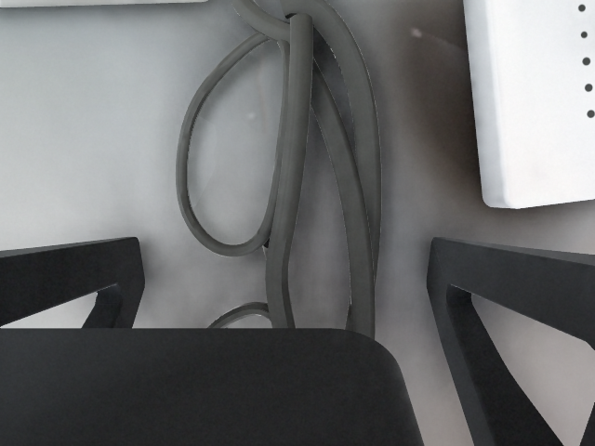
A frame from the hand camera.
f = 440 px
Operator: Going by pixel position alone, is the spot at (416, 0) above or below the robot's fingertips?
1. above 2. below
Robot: 1
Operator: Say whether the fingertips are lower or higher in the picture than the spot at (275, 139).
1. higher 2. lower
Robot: 2
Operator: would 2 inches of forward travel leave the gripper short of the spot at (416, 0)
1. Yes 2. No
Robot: 2
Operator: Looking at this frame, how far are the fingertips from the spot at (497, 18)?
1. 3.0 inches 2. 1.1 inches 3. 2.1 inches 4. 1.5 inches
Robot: 1
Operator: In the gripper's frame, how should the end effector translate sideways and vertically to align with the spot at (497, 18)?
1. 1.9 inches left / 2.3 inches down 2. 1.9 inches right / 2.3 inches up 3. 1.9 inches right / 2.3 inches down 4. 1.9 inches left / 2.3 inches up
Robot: 2
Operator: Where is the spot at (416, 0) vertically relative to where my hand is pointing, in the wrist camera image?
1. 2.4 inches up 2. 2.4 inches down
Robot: 1
